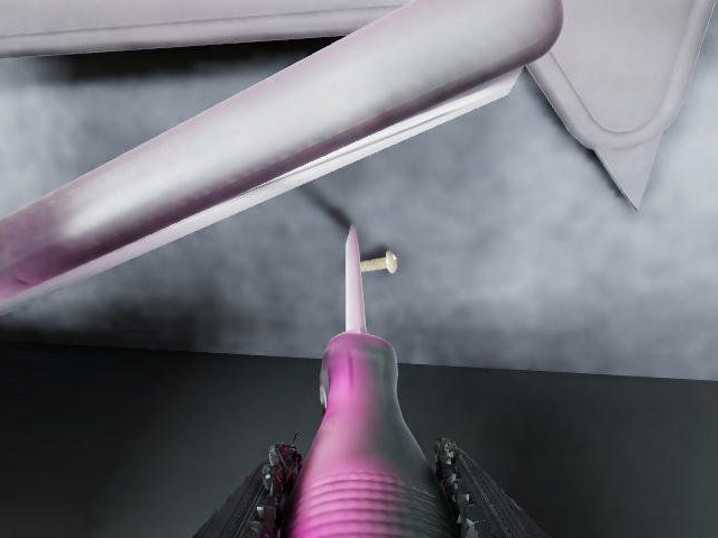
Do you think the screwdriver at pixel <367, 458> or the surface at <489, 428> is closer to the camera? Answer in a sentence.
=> In this photo, of the screwdriver at pixel <367, 458> and the surface at <489, 428>, the one closer to the camera is the screwdriver at pixel <367, 458>.
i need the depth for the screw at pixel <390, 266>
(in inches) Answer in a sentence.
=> The distance from the camera to the screw at pixel <390, 266> is 10.3 inches.
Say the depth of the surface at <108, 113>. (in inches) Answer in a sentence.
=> The camera's distance to the surface at <108, 113> comes out to 11.0 inches.
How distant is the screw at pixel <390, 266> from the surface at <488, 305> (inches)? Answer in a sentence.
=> The real-world distance between the surface at <488, 305> and the screw at pixel <390, 266> is approximately 2.2 inches.
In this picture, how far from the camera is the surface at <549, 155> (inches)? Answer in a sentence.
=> The range from the camera to the surface at <549, 155> is 9.4 inches.
